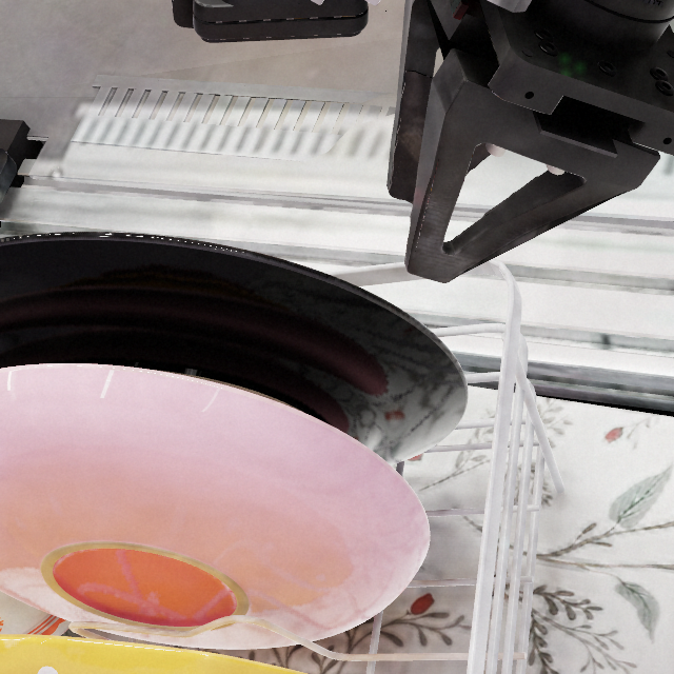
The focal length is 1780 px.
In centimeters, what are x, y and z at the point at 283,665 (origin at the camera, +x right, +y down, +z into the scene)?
(-2.2, 13.5, 73.2)

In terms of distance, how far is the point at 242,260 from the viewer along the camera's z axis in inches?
22.67

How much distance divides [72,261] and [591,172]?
0.570 ft

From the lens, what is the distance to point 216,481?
0.58 m

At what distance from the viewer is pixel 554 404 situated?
74.9cm

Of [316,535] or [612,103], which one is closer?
[612,103]

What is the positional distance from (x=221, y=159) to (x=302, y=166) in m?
0.05

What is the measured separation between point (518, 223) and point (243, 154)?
0.37 meters

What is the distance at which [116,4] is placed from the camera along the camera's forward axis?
1.00m

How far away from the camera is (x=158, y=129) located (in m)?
0.93

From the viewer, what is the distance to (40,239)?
0.58m

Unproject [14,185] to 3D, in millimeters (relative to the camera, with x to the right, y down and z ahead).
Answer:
(-174, -82, 963)

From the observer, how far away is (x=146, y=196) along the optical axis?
92.7 centimetres

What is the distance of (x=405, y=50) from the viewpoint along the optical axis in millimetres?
548

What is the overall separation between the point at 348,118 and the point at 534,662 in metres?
0.31

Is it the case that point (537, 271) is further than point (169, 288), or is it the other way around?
point (537, 271)

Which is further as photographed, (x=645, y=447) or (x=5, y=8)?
(x=5, y=8)

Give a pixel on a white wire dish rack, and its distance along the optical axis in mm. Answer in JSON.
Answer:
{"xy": [518, 371], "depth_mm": 649}
